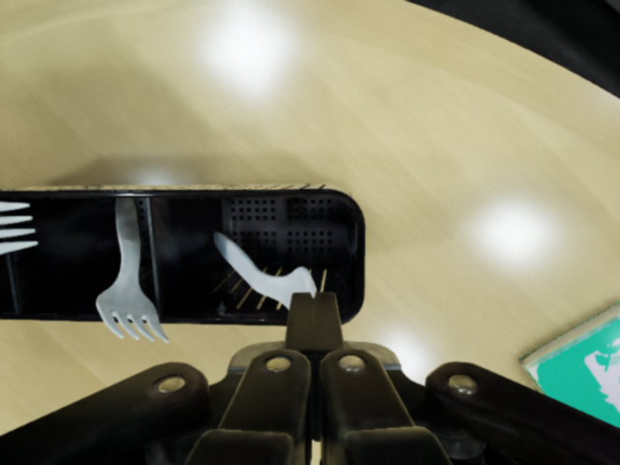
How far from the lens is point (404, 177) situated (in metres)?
0.26

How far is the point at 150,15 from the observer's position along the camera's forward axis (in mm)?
252

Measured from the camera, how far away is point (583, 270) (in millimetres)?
261

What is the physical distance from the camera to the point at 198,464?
0.04 meters

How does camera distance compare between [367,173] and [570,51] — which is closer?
[367,173]

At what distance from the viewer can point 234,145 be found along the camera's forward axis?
10.43 inches

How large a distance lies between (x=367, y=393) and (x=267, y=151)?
22.4cm

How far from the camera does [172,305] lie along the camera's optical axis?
185mm

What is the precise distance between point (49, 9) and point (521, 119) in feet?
1.09

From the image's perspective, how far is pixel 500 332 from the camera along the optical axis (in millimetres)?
276

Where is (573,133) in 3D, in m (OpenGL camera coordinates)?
(0.174, 0.065, -0.243)

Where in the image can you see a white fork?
[261,280]

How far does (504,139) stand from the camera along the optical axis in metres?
0.25

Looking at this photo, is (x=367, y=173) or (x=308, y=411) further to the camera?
(x=367, y=173)

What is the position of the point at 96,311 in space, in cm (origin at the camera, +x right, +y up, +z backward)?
(-10.4, -3.9, -18.0)

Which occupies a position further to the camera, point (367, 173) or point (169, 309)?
point (367, 173)

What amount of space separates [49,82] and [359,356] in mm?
309

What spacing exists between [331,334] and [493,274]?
22.2 cm
